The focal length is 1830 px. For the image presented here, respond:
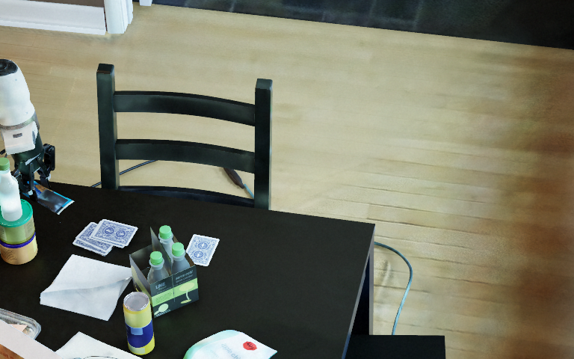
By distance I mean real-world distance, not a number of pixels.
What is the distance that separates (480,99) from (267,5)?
81.6 centimetres

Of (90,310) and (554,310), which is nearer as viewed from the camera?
(90,310)

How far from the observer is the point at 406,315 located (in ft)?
16.370

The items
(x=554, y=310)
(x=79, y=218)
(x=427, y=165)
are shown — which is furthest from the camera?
(x=427, y=165)

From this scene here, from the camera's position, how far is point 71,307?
13.214ft

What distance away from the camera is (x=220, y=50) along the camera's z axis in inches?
229.29

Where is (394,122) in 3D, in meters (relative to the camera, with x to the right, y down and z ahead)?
(0.328, -0.174, 5.562)

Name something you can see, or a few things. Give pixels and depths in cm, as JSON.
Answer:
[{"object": "granola bar", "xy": [50, 198], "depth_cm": 416.4}, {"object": "playing card", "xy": [116, 233], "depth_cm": 417.6}, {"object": "black wooden chair", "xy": [160, 150], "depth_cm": 426.6}, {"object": "white folded paper", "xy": [99, 300], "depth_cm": 403.8}]

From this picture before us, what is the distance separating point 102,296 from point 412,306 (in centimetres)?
123.2

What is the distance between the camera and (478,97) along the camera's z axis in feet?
18.498

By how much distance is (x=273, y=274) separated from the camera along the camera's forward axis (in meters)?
4.086

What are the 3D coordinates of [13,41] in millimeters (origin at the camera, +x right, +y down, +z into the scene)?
(-876, -442, 5874)

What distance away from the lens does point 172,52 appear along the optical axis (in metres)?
5.820

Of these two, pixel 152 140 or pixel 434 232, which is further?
pixel 434 232

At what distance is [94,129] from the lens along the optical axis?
5561mm

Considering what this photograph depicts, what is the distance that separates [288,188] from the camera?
17.590ft

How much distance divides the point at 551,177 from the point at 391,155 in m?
0.478

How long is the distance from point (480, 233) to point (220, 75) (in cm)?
103.7
